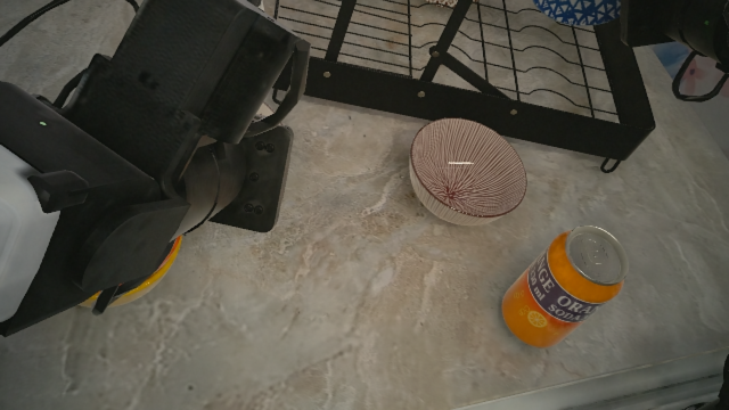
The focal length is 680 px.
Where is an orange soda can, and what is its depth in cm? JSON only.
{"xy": [584, 252], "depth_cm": 52.9}
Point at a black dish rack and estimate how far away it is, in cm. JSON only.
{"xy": [486, 106], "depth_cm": 67.7}
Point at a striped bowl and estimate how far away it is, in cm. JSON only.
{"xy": [485, 169], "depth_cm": 67.4}
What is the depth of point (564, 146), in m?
0.720
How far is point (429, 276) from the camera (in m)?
0.619
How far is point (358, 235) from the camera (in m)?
0.624
